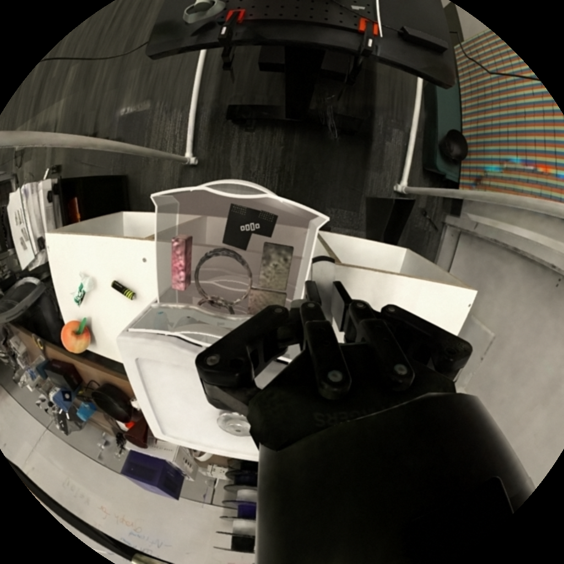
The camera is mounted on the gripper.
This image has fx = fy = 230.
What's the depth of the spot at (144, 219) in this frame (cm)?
Estimated at 57.8 cm.
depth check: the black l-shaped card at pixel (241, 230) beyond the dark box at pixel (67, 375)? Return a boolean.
false
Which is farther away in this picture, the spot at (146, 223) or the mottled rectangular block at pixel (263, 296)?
Farther: the spot at (146, 223)
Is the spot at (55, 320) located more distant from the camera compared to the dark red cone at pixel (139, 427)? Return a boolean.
true
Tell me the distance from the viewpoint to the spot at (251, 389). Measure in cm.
About 7.9 cm from the camera.
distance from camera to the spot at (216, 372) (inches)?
Maybe 3.0 in.
